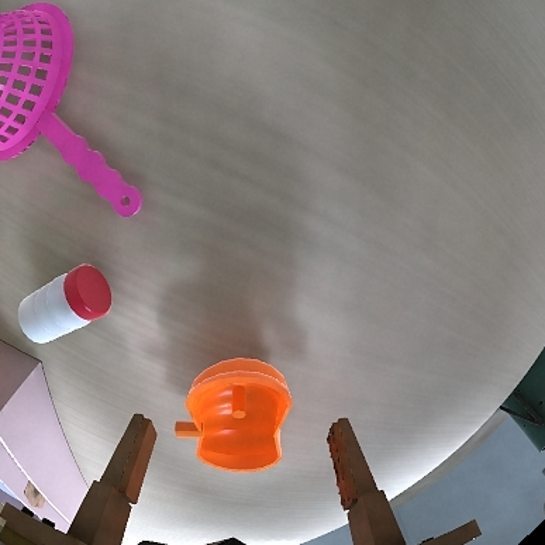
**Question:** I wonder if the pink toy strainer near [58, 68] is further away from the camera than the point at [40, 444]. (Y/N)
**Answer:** N

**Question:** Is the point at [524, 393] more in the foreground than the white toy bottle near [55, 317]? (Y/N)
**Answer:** N

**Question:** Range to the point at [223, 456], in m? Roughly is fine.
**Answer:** It's 0.11 metres away.

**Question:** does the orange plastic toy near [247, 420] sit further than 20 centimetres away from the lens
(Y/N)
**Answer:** N

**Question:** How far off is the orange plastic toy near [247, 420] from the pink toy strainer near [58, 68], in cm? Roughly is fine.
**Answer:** About 18 centimetres, straight-line.

